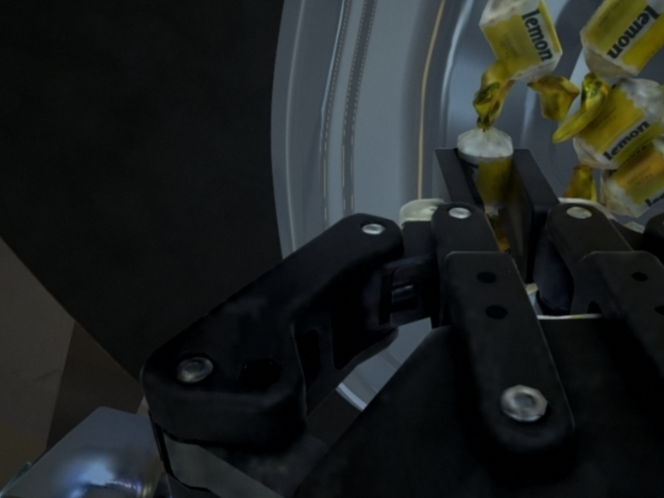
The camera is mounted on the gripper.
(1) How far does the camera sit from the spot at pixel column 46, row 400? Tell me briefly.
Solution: I'd estimate 1604 mm.
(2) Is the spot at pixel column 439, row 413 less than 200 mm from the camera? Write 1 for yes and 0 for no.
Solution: 1
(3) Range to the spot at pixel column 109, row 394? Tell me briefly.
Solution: Estimated at 1524 mm.
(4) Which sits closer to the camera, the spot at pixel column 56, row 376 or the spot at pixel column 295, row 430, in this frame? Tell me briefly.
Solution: The spot at pixel column 295, row 430 is in front.
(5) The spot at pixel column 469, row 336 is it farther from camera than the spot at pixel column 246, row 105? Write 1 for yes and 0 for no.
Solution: 0
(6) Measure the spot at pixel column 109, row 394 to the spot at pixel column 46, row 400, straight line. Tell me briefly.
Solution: My estimate is 204 mm.
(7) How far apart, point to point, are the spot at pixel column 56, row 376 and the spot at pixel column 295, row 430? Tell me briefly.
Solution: Roughly 1622 mm.
